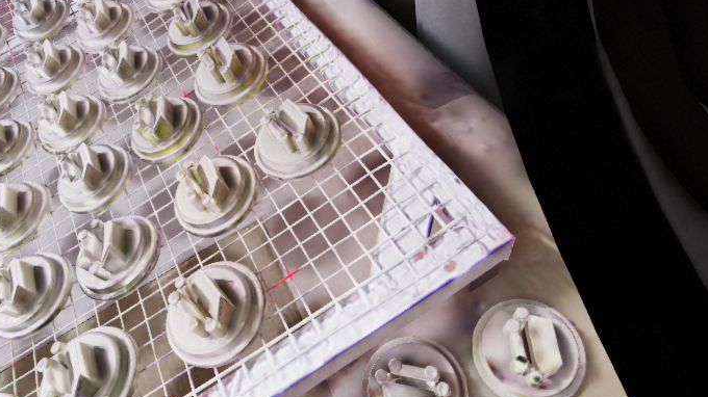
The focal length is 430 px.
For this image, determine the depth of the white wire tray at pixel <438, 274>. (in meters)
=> 0.251 m
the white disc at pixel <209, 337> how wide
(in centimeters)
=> 6.3 cm
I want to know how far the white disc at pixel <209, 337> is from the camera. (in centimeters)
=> 25.5 cm
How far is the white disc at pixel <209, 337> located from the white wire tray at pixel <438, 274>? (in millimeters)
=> 139 mm
